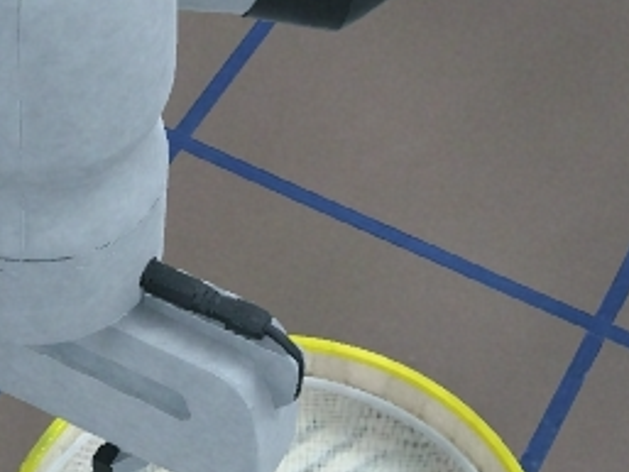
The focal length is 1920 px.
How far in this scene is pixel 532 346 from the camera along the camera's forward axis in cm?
98.1

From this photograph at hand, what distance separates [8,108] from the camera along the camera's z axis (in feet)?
1.785

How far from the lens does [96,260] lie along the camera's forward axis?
0.608 metres

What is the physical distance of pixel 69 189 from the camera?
0.581 meters

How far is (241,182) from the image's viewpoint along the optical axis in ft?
3.371

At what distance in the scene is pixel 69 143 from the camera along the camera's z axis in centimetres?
55.9

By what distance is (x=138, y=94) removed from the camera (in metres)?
0.562

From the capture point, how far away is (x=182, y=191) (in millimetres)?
1019

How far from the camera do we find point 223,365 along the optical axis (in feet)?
2.098

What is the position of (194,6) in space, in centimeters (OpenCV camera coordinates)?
(-4.0, -7.7, 64.0)

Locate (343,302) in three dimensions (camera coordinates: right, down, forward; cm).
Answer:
(1.5, 3.4, 98.5)

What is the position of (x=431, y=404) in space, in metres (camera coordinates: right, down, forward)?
(0.049, 0.071, 0.813)
